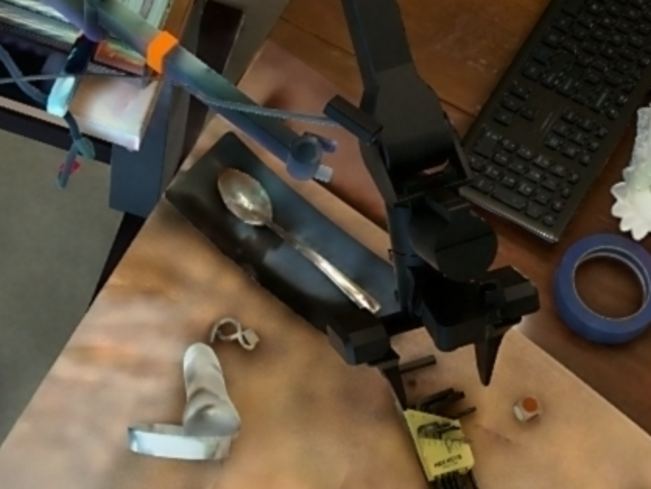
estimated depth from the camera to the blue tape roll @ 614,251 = 1.8 metres.
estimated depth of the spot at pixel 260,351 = 1.8 metres.
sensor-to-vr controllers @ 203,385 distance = 1.7 metres.
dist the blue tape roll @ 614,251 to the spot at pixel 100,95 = 0.5 metres.
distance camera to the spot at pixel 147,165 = 2.4 metres.
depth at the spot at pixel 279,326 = 1.8 metres.
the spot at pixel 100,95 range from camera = 1.8 metres.
